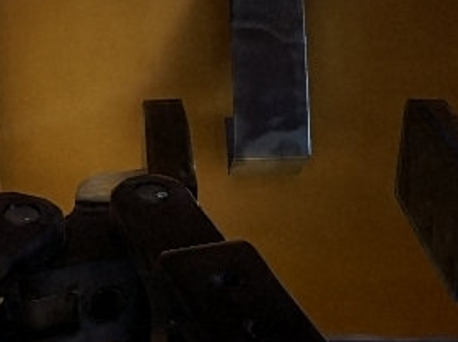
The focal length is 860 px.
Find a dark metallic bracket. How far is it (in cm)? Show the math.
Position in the image: (274, 25)
Edges: (231, 58), (306, 60)
Apparent size = sqrt((306 - 231)^2 + (60 - 58)^2) = 75 px
Actual size ≈ 2.5 cm
Depth = focal length * actual size / apparent size = 860 * 2.5 / 75 = 28.7 cm
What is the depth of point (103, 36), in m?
0.308
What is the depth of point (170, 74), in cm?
31.4
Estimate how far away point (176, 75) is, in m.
0.314
